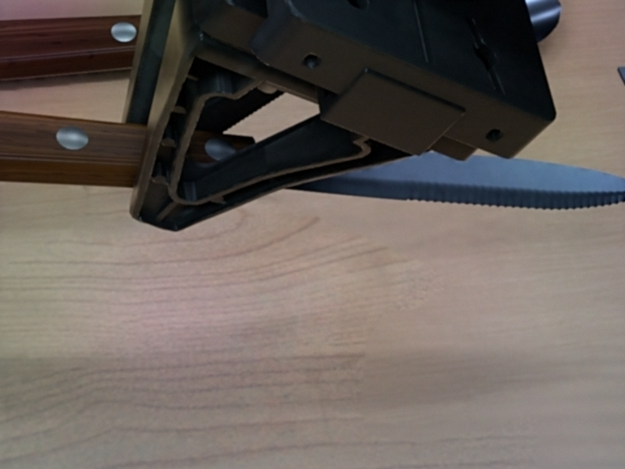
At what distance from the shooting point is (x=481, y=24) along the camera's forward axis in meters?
0.320

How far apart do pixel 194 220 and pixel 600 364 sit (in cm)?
13.3

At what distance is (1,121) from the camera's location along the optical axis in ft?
1.221

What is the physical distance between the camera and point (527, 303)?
1.507 ft

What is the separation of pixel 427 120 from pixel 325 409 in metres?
0.142

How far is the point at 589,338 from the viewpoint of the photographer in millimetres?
456

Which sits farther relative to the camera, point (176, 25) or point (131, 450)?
point (131, 450)

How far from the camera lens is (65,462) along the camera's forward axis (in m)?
0.413

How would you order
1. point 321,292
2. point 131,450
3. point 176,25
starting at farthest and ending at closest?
point 321,292, point 131,450, point 176,25

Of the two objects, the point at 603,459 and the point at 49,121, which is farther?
the point at 603,459

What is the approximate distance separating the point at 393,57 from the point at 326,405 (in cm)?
15.8

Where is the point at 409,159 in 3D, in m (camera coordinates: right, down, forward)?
(0.024, -0.018, 0.401)

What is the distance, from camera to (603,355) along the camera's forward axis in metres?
0.453

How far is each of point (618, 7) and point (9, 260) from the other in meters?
0.216

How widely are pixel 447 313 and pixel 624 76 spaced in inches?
4.29

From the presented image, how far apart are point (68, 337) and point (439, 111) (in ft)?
0.536

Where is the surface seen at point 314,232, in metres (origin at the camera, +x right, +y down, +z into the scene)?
(0.001, 0.000, 0.464)

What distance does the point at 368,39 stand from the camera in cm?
29.3

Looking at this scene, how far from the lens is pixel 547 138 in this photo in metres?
0.495

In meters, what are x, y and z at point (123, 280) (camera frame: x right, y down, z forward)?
(-0.052, 0.013, 0.446)

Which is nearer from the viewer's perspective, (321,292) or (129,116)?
(129,116)

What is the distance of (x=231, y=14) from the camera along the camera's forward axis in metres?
0.310

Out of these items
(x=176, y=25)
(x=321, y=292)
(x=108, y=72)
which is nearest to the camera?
(x=176, y=25)
